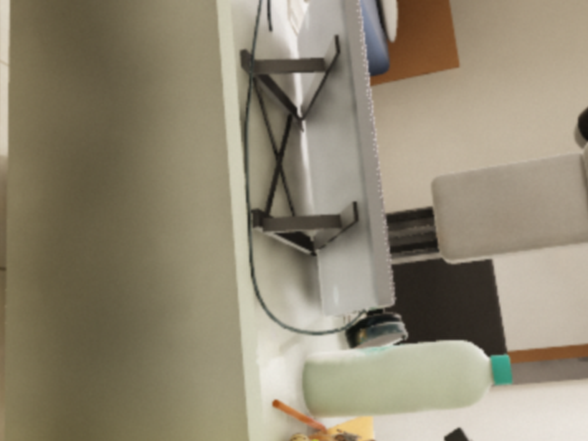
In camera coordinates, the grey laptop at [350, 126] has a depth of 55.8 cm.
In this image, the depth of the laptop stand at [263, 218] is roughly 57.9 cm.
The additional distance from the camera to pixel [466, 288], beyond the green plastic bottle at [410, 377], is 143.4 cm.
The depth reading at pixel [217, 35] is 64.4 cm.
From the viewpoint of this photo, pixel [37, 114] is 70.3 cm away.
